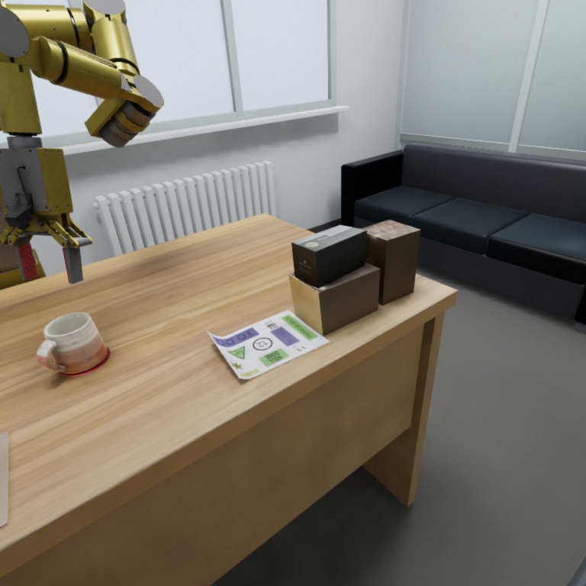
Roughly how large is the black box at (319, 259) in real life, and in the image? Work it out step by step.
Physical span ~ 14.6 cm
Edges: (293, 269), (366, 243)
Span in pixels = sqrt((366 - 293)**2 + (269 - 243)**2) = 77 px
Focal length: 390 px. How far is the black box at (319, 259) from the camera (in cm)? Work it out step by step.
Depth = focal length * physical span / span in pixels = 390 * 14.6 / 77 = 73.9 cm
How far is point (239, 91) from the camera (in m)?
2.236
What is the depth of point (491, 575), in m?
1.059
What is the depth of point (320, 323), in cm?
72.1
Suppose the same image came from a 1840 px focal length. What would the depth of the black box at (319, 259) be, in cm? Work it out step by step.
Depth = focal length * physical span / span in pixels = 1840 * 14.6 / 77 = 348.9 cm
